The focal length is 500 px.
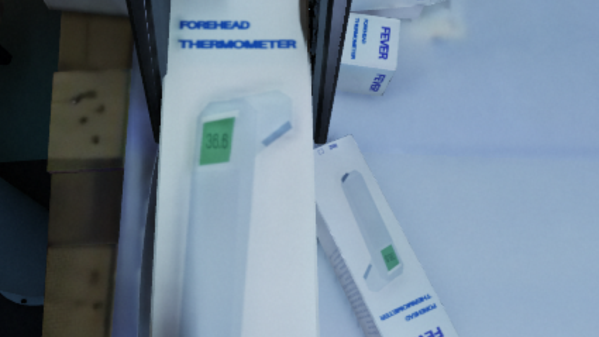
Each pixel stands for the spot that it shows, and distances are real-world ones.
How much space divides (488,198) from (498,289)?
71 millimetres

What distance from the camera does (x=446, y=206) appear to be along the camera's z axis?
399 millimetres

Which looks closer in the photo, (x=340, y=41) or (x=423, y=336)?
(x=340, y=41)

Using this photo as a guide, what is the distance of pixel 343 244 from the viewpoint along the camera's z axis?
1.090ft

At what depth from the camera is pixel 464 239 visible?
39.0cm

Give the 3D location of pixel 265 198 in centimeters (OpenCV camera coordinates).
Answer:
(-1.0, 0.8, 14.2)

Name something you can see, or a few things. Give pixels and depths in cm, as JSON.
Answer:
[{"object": "white product box", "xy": [377, 272], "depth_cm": 32.8}]

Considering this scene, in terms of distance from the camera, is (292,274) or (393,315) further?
(393,315)

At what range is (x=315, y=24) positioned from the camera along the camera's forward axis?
149mm

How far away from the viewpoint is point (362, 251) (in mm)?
332

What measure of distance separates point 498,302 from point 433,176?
0.343ft

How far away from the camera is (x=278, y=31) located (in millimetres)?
160

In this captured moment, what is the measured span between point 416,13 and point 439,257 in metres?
0.209

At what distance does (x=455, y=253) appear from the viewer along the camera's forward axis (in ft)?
1.265

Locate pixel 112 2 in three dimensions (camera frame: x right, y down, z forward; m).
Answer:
(-0.157, -0.139, 0.415)

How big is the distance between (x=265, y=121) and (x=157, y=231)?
0.045 m

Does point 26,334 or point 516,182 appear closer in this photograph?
point 516,182

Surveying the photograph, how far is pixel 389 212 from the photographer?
0.343 metres
